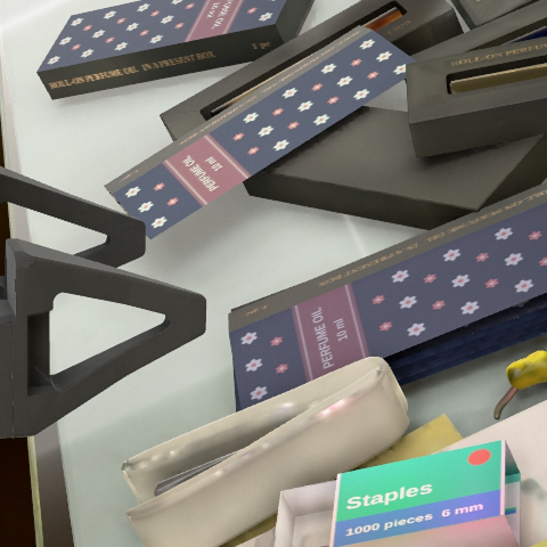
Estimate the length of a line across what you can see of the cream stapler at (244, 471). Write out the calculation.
Physical size ≈ 12.4 cm
Edge pixels: (128, 521), (406, 402)
Size in pixels = sqrt((406 - 128)^2 + (521 - 402)^2) = 302 px
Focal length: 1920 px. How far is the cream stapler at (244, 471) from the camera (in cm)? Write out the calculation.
Depth = focal length * physical size / size in pixels = 1920 * 12.4 / 302 = 78.8 cm
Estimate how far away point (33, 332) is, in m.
0.664
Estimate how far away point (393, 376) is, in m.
0.798
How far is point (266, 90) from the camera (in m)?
1.025
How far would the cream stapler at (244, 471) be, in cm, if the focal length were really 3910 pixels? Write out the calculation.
Depth = focal length * physical size / size in pixels = 3910 * 12.4 / 302 = 160.5 cm
